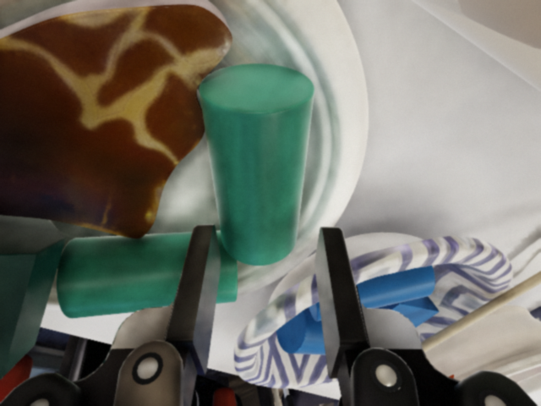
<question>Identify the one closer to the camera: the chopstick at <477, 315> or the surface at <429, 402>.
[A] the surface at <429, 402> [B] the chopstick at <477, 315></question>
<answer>[A]</answer>
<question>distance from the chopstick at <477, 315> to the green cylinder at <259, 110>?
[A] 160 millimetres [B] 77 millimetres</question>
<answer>[A]</answer>
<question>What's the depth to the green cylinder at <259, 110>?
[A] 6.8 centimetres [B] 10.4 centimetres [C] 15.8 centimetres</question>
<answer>[A]</answer>
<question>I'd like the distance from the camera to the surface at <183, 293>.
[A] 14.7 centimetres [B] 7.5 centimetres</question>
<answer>[B]</answer>
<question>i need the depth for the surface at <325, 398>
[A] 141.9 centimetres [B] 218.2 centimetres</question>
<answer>[A]</answer>
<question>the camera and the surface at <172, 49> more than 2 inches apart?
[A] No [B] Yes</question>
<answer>[B]</answer>
